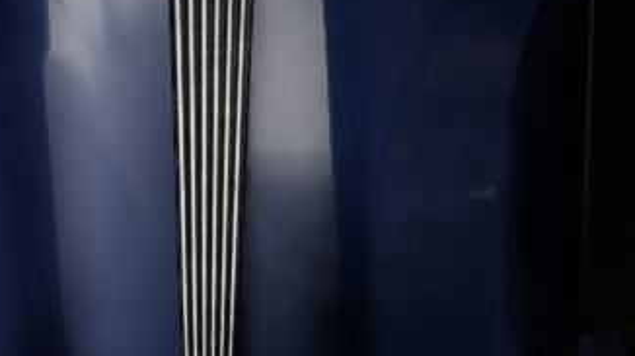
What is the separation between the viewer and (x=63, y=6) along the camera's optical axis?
0.568ft

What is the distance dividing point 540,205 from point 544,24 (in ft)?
0.089

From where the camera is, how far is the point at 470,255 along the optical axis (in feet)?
0.603

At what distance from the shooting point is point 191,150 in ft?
0.572

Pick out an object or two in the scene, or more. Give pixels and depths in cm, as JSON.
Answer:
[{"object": "ribbed fork", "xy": [207, 234], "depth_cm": 17.7}]

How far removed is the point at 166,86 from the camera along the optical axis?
17.8 centimetres

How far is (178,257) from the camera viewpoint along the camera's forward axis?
177 millimetres

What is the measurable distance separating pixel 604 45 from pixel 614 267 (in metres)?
0.033

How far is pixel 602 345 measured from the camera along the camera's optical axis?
0.153m

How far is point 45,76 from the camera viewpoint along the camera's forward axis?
175mm

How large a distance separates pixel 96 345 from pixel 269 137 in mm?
40

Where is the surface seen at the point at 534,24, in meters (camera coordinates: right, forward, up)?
(0.031, 0.181, 0.022)

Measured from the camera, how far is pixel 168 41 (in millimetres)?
176

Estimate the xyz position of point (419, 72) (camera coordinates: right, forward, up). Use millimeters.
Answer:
(13, 158, 13)
